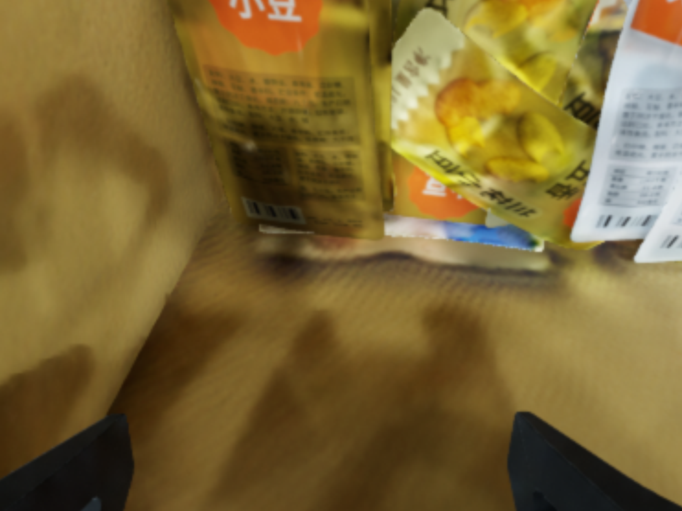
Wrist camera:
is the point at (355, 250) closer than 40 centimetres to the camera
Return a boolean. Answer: True
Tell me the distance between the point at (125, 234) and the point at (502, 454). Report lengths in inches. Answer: ~4.9 inches
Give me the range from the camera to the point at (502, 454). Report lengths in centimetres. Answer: ~15.5 centimetres
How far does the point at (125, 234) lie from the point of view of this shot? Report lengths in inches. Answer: ~6.7 inches
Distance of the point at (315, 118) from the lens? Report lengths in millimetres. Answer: ~198 millimetres
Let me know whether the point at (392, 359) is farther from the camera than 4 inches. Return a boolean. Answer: True
